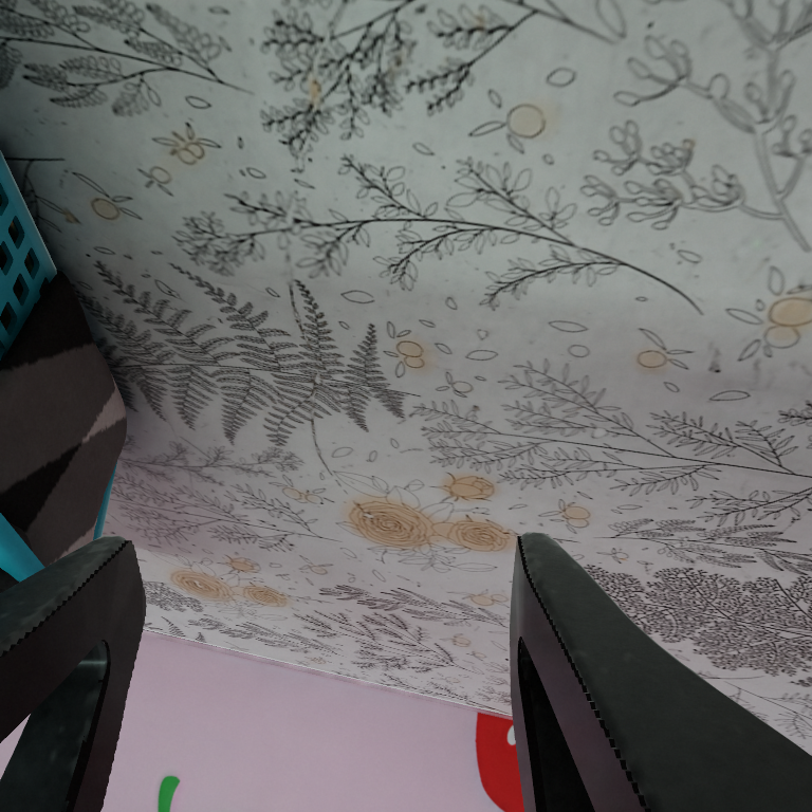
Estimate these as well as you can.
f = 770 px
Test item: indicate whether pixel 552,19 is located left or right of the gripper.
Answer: Right
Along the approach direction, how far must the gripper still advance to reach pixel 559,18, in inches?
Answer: 4.1 in
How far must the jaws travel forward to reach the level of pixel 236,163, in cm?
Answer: 14.0 cm
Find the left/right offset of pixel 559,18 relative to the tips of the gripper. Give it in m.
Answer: 0.045 m right
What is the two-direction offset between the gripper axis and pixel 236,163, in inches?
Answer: 1.4 in left, then 1.0 in up
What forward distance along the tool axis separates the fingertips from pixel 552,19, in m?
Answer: 0.106 m
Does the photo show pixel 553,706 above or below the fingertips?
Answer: Below
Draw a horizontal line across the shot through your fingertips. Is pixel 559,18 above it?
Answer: Yes
